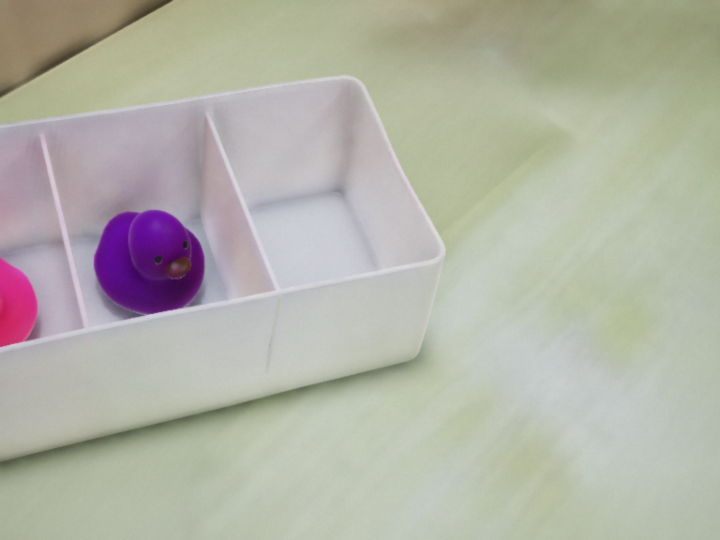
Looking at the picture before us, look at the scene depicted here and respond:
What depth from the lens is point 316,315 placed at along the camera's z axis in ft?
1.334

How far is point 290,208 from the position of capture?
510 mm

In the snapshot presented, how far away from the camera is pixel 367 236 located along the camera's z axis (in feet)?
1.639

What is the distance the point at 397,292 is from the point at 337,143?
111 millimetres

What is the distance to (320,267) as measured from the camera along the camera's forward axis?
488 millimetres

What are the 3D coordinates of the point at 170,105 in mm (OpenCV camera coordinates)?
(-84, -73, 440)

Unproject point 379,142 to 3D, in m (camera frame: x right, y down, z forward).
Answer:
(0.009, -0.058, 0.456)

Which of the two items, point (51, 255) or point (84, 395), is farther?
point (51, 255)

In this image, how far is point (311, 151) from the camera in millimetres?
493

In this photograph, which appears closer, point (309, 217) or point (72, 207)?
point (72, 207)

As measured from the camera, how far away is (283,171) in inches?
19.51

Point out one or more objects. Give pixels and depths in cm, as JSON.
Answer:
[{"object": "purple rubber duck", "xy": [150, 243], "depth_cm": 42.4}]

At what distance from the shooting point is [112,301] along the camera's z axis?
0.460 m

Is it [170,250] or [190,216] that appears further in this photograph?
[190,216]

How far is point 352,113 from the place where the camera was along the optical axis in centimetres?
48.0

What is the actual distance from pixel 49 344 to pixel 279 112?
16.5 centimetres

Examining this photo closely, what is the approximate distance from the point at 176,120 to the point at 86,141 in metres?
0.040

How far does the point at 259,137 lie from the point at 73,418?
15.8cm
